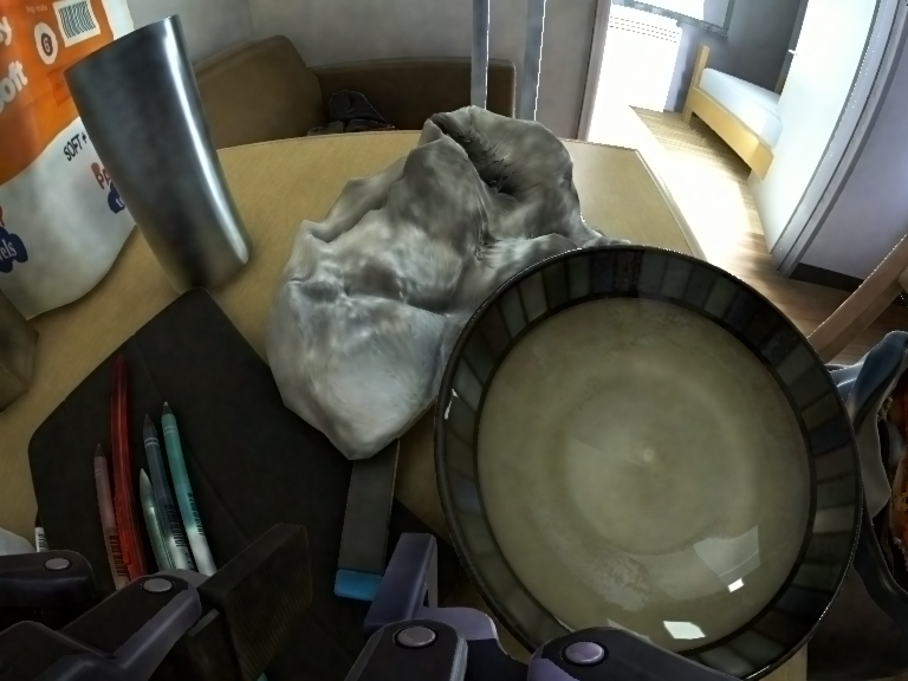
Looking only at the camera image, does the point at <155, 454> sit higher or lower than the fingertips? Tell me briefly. The point at <155, 454> is higher in the camera image.
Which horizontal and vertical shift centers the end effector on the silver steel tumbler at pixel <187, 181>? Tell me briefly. Roughly 140 mm left and 162 mm up.
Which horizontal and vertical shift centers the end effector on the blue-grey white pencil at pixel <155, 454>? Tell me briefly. Roughly 130 mm left and 4 mm up.
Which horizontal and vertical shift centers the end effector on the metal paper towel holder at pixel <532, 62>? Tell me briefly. Roughly 68 mm right and 224 mm up.
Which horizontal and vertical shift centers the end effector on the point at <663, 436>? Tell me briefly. Roughly 130 mm right and 15 mm up.
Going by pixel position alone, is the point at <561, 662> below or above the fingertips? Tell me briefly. The point at <561, 662> appears below the fingertips in the photo.
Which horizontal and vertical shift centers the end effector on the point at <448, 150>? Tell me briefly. Roughly 20 mm right and 159 mm up.
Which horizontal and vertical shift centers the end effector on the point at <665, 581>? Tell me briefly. Roughly 113 mm right and 43 mm down.
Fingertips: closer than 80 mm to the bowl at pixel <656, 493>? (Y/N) N
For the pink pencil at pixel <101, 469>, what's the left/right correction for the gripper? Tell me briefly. Roughly 171 mm left.
